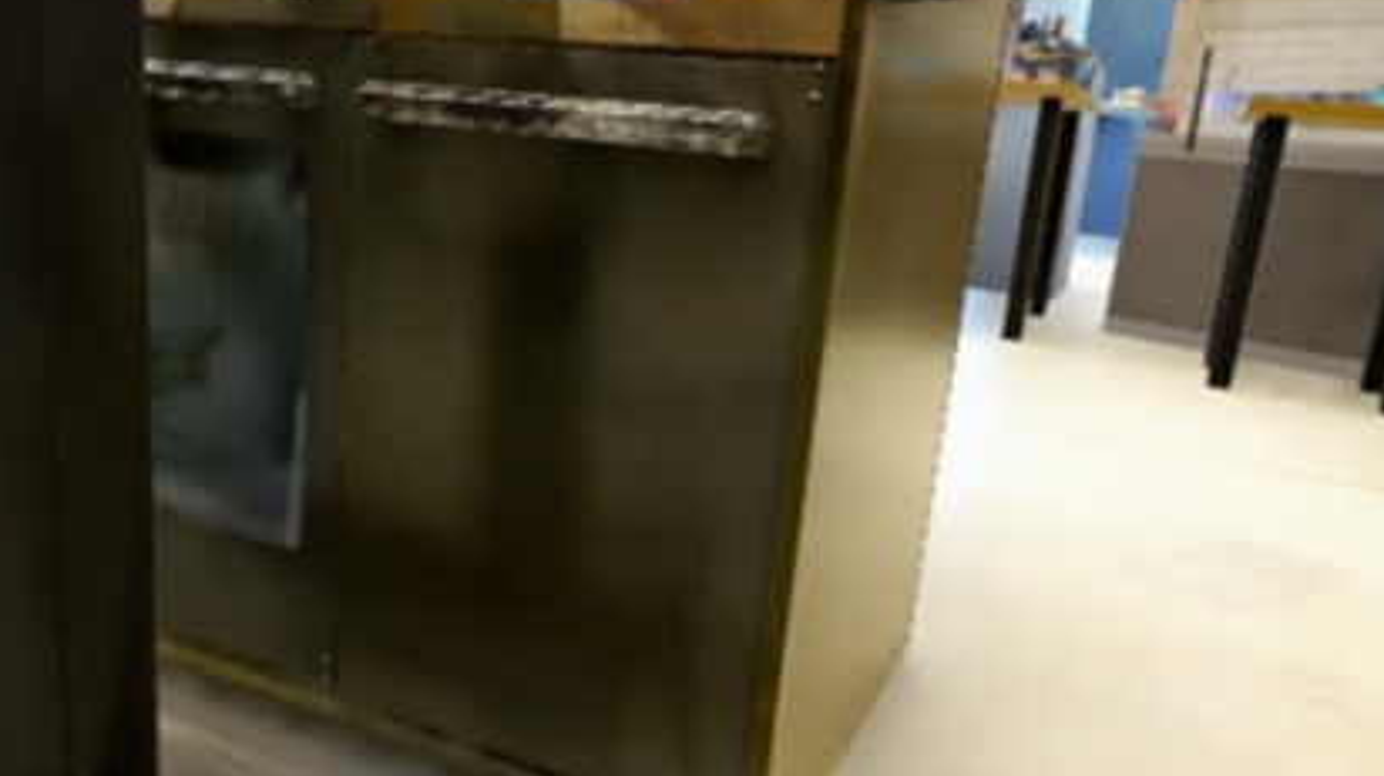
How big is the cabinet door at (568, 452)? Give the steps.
Physical span ≈ 42.4 cm
Opposite edges: (550, 769), (593, 50)
Span in pixels = √((593 - 550)² + (769 - 50)²) = 720 px
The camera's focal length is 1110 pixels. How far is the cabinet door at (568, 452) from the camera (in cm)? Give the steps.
Depth = focal length · physical span / span in pixels = 1110 · 42.4 / 720 = 65.4 cm
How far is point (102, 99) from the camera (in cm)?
45.7
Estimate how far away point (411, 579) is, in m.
0.70
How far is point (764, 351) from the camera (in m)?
0.57
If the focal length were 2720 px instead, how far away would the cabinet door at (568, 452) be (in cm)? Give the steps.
Depth = focal length · physical span / span in pixels = 2720 · 42.4 / 720 = 160.2 cm
